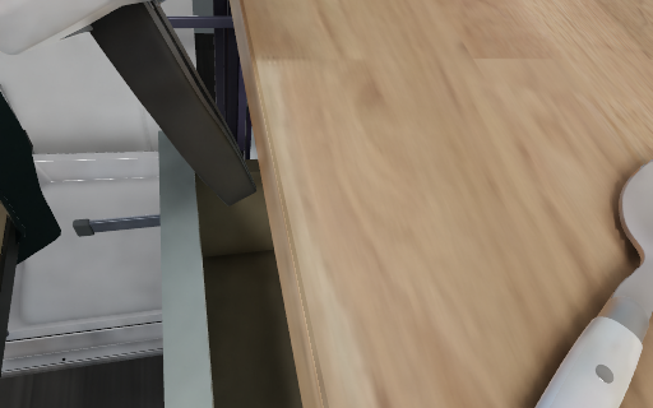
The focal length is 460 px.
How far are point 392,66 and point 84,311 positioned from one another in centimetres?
75.9

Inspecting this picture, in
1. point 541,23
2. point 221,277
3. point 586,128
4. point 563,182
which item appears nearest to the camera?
point 563,182

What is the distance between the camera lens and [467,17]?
225 mm

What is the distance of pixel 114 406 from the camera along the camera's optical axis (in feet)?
2.978

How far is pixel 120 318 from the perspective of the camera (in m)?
0.745

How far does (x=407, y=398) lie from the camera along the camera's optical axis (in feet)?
0.368

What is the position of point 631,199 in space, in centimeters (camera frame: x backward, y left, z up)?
(-16.1, -10.6, 0.2)

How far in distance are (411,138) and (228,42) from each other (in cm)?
70.5

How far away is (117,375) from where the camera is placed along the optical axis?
94.1cm

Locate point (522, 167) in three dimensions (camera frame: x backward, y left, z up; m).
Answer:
(-0.168, -0.071, 0.013)

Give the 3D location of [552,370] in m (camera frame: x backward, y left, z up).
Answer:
(-0.123, -0.060, -0.044)

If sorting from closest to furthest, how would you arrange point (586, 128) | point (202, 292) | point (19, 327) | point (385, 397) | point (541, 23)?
point (385, 397) → point (586, 128) → point (202, 292) → point (541, 23) → point (19, 327)

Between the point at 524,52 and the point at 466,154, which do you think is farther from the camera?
the point at 524,52

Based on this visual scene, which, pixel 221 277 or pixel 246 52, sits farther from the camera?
pixel 221 277

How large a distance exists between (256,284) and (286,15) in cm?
20.2

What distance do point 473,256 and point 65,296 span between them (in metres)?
0.813

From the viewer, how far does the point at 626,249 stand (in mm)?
153

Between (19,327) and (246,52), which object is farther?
(19,327)

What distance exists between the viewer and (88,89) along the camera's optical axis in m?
0.888

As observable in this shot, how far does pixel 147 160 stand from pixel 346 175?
0.876 m

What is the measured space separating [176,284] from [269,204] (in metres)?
0.078

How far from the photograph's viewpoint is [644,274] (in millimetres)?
134

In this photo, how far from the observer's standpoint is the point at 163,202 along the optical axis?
23.6 cm
